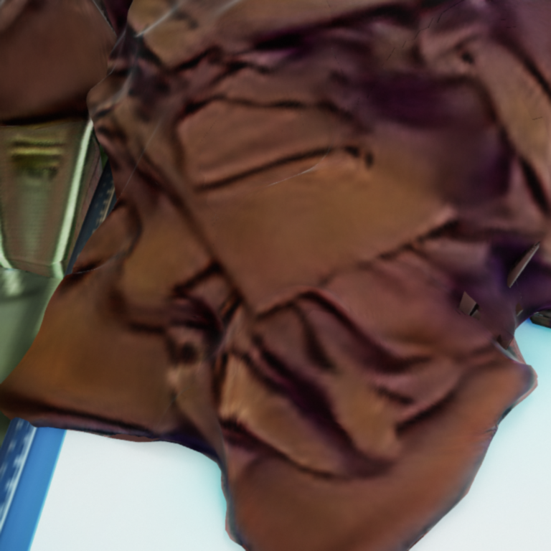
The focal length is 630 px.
Give me the range from the camera to the spot at pixel (x=205, y=44).
A. 300 millimetres
B. 192 millimetres
A. 300 millimetres
For the log: distance between the spot at pixel (x=427, y=24) and the crumpled brown fabric at (x=315, y=392)?
A. 151 millimetres
B. 293 millimetres
C. 78 millimetres
A. 151 millimetres
I'm trying to figure out how much farther back the spot at pixel (x=164, y=57) is than the crumpled brown fabric at (x=315, y=392). Any idea?
A. 31 millimetres
B. 56 millimetres
C. 17 millimetres
D. 101 millimetres
D. 101 millimetres
